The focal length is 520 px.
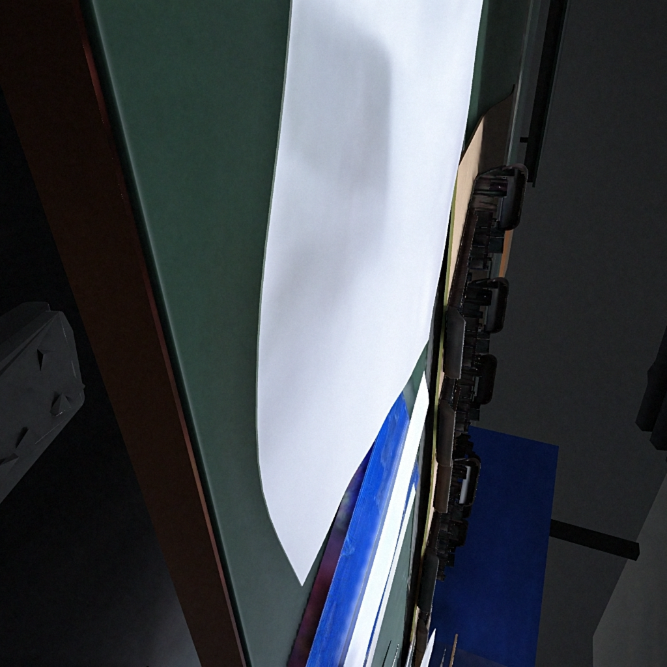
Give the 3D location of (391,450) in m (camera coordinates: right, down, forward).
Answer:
(0.033, 0.066, 0.292)

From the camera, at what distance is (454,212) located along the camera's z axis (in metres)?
0.358

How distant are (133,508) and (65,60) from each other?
122.4cm

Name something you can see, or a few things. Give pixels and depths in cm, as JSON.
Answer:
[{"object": "black plastic housing", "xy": [478, 232], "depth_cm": 48.9}, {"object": "white sheet", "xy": [329, 351], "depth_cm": 15.6}, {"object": "white strip", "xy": [379, 577], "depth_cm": 30.7}]

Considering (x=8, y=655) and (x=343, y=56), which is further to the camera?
(x=8, y=655)

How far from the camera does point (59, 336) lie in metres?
0.067

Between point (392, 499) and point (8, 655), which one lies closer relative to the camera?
point (392, 499)

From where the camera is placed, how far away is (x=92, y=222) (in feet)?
0.304

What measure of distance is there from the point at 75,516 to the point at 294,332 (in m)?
1.045

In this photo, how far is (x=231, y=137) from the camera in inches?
4.30

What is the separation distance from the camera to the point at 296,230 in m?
0.122

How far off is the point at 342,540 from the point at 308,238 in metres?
0.155

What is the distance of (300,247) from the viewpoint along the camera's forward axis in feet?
0.412

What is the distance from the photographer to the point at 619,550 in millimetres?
1593

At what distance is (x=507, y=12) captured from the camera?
1.985ft

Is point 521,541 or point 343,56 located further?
point 521,541

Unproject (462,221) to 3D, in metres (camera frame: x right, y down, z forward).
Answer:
(0.111, -0.096, 0.445)

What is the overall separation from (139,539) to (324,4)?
4.224 feet
